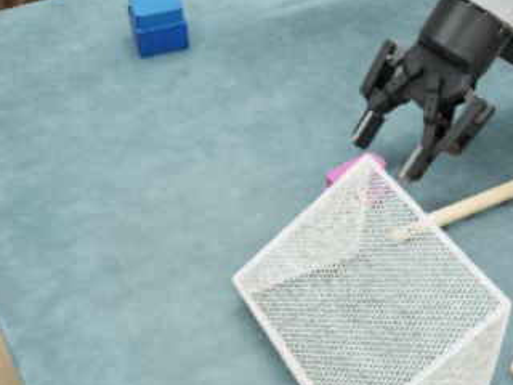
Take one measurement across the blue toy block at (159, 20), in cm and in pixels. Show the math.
Physical span ≈ 7.0 cm
Edge pixels: (129, 27), (184, 16)
Span in the image = √((184 − 129)² + (27 − 16)²) = 56 px
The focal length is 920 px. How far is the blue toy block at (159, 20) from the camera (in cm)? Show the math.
Distance = focal length × physical span / span in the image = 920 × 7.0 / 56 = 115.0 cm
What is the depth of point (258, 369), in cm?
78.5
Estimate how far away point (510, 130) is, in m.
0.985
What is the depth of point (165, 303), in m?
0.846
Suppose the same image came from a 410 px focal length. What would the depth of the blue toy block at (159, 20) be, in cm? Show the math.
Distance = focal length × physical span / span in the image = 410 × 7.0 / 56 = 51.2 cm
